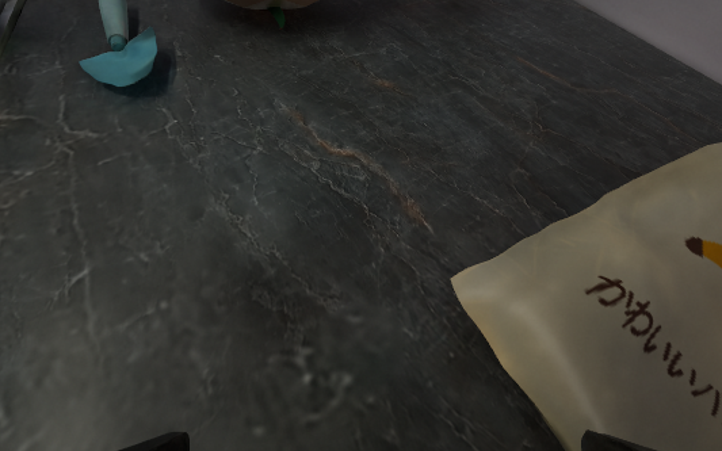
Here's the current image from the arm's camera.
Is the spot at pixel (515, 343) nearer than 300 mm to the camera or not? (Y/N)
Y
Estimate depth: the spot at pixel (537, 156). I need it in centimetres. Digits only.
33.9
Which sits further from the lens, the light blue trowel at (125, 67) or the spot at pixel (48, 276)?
light blue trowel at (125, 67)
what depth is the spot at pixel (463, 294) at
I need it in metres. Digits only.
0.200
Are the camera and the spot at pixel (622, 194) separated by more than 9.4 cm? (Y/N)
Y
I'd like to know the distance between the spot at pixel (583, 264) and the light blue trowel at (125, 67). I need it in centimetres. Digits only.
39.0
